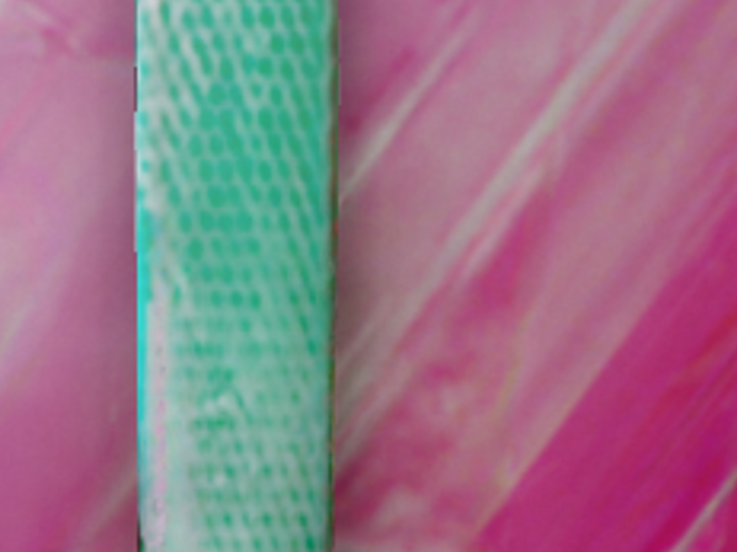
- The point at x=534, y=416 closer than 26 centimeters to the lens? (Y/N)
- Y
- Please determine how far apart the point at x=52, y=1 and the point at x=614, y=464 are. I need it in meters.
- It's about 0.057 meters.
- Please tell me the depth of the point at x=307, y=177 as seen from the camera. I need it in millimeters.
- About 117 millimeters.
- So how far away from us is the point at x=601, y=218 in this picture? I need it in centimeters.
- Maybe 12.2 centimeters.
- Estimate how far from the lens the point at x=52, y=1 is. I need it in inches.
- The camera is 4.6 inches from the point at x=52, y=1.
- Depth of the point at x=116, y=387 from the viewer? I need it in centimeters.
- It's roughly 12.1 centimeters from the lens.
